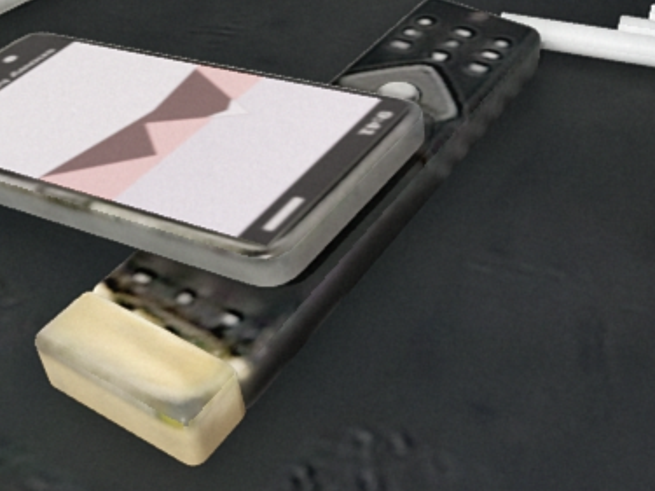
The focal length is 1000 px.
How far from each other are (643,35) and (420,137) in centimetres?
10.5

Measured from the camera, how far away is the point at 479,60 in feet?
1.001

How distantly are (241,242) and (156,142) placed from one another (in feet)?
0.185

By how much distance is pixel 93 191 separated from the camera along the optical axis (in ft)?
0.841

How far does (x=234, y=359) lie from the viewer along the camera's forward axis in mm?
221

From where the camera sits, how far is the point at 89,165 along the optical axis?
267 millimetres

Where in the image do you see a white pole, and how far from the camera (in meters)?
(608,41), 0.322 meters

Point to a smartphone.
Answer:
(278, 184)

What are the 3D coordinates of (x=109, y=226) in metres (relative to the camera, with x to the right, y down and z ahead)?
(-0.054, -0.005, 0.251)

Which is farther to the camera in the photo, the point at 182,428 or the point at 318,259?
the point at 318,259

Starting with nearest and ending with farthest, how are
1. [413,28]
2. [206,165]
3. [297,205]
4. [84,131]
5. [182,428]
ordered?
[182,428]
[297,205]
[206,165]
[84,131]
[413,28]

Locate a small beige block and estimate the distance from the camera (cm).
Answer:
[179, 392], 21.5 cm

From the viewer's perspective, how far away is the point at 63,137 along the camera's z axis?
11.09 inches

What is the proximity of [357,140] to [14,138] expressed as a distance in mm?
101

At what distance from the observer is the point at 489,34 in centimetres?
31.6

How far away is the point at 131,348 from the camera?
225 millimetres

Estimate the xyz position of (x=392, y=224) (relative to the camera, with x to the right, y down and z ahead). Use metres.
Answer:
(0.017, -0.006, 0.264)

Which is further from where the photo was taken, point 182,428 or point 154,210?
point 154,210

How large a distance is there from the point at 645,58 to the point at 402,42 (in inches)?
3.13

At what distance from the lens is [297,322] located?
0.235 meters
